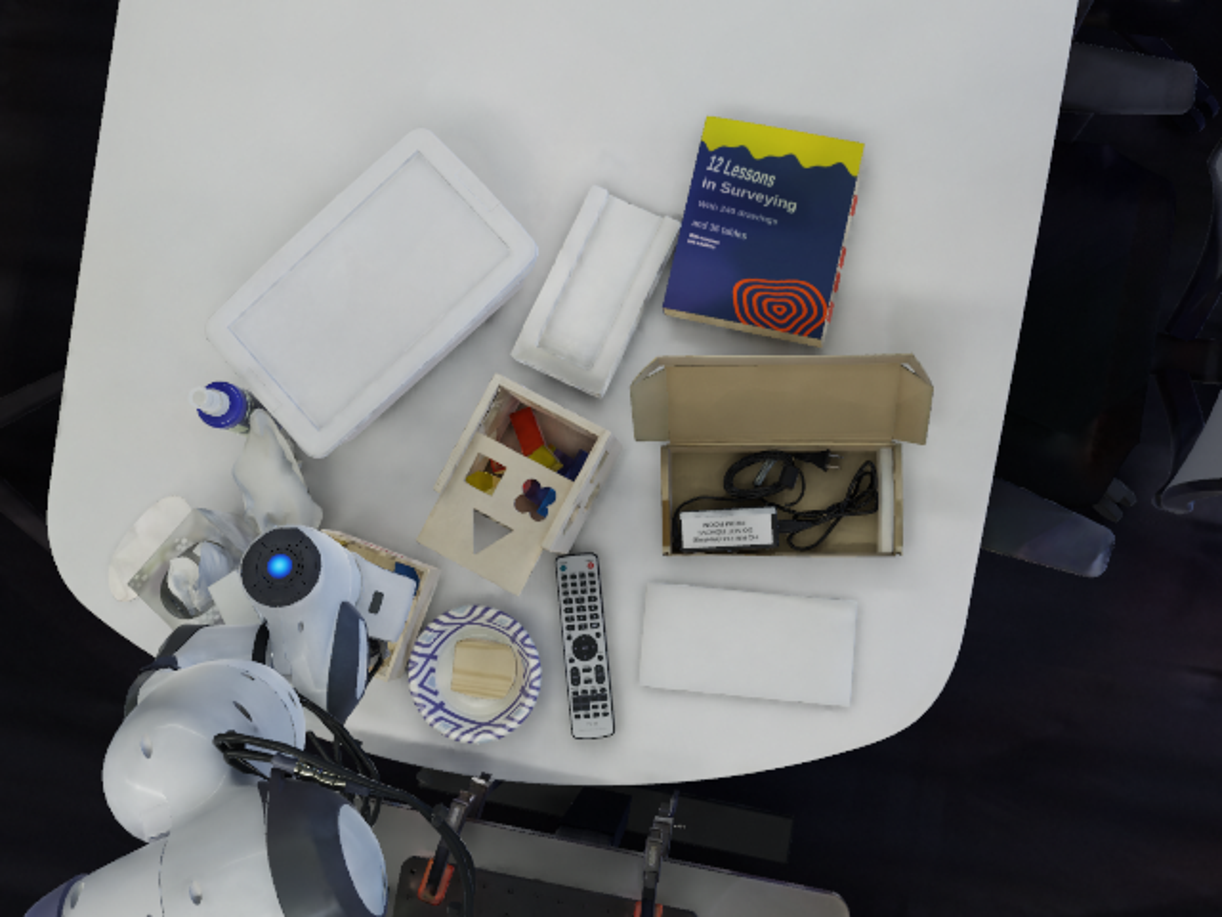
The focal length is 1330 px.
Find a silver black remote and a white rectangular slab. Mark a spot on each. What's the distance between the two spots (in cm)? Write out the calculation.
Silver black remote: pixel (585, 575), depth ≈ 148.4 cm
White rectangular slab: pixel (757, 629), depth ≈ 147.3 cm
Offset across the image ≈ 20.0 cm
Depth offset = 148.4 - 147.3 = 1.1 cm
Straight-line distance = √(offset across the image² + depth offset²) = √(20.0² + 1.1²) = 20.0 cm
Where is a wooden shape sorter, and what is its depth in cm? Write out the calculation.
Position in the image: (518, 566)
Edges: (473, 571), (561, 405)
Apparent size = √((561 - 473)² + (571 - 405)²) = 188 px
Actual size ≈ 19.6 cm
Depth = focal length · actual size / apparent size = 1330 · 19.6 / 188 = 138.7 cm
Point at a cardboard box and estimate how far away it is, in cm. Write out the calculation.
Position in the image: (802, 404)
Edges: (660, 458), (902, 454)
Apparent size = √((902 - 660)² + (458 - 454)²) = 242 px
Actual size ≈ 26.3 cm
Depth = focal length · actual size / apparent size = 1330 · 26.3 / 242 = 144.5 cm
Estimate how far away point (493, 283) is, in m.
1.43
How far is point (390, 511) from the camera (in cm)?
153.7
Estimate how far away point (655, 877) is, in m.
1.28
